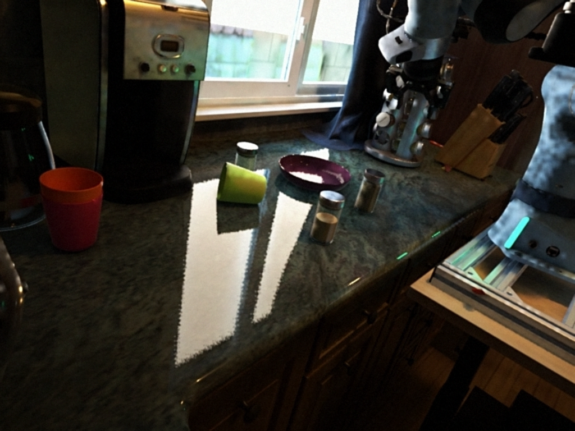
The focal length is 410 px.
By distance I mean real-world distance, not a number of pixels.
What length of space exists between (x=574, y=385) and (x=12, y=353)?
0.75 metres

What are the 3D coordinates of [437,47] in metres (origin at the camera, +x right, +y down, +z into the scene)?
(0.274, -0.306, 0.744)

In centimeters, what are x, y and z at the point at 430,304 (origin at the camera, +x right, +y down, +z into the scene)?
(26.1, 16.2, 74.2)

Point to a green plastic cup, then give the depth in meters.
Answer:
(240, 189), 0.782 meters

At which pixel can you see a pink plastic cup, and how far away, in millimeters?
[66, 236], 560 millimeters

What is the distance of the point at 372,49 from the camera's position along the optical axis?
1295 millimetres

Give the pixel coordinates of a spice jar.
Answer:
(320, 236)

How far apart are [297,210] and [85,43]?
473mm

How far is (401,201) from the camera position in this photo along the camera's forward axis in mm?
1012

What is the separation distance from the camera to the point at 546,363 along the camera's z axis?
0.64 m

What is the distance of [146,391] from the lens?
1.353 ft

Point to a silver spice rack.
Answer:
(375, 150)

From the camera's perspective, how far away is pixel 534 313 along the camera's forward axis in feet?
2.29

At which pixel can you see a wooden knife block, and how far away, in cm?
(470,148), 129.6 cm

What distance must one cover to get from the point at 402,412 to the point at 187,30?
4.971 ft

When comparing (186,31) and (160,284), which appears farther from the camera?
(186,31)

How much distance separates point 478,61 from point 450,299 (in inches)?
43.18

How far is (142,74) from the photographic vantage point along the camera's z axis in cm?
64.3

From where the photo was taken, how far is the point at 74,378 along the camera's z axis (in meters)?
0.41

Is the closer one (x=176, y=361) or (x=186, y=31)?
(x=176, y=361)

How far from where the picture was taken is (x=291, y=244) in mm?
721

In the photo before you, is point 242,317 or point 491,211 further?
point 491,211

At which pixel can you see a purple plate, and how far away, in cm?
(311, 168), 108.0 cm
